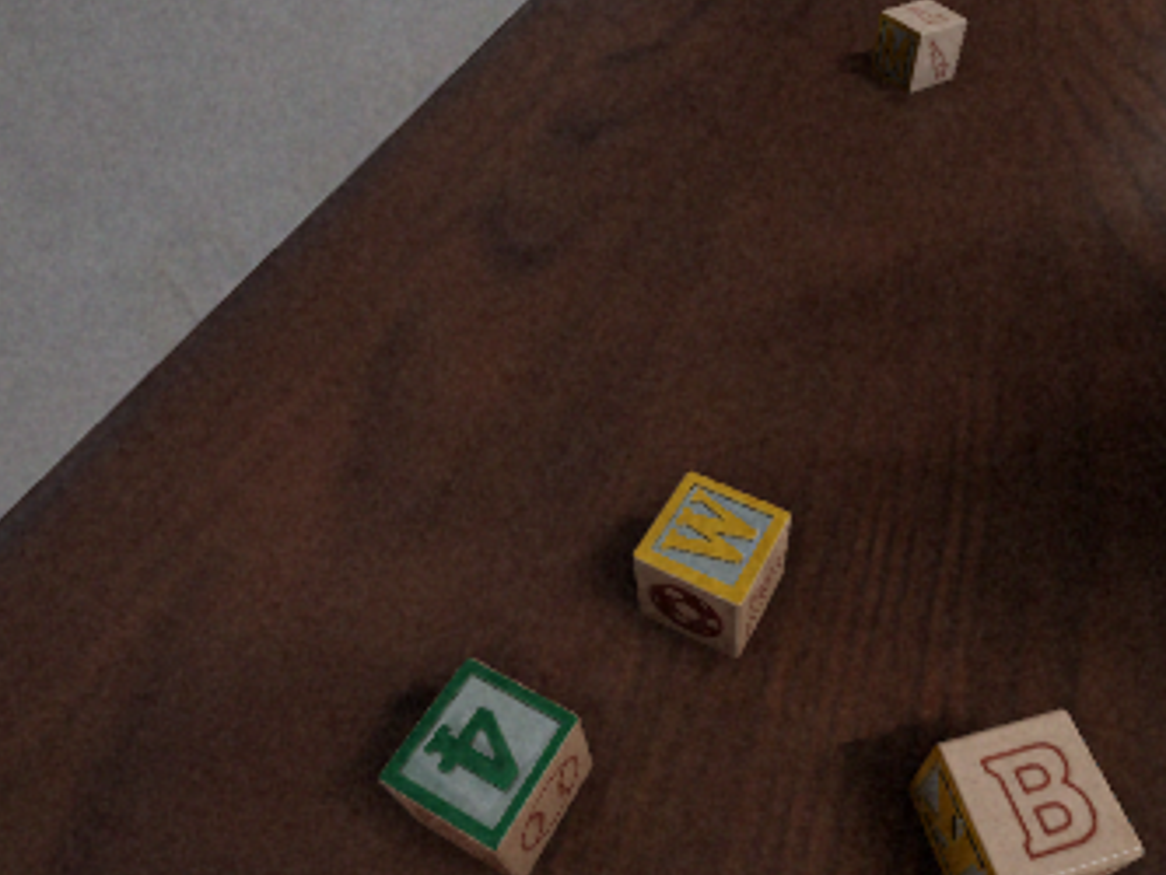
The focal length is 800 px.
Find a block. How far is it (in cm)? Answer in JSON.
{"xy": [1006, 852], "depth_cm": 15.1}
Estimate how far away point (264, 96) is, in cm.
29.2
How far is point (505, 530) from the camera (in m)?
0.23
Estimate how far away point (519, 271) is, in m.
0.31
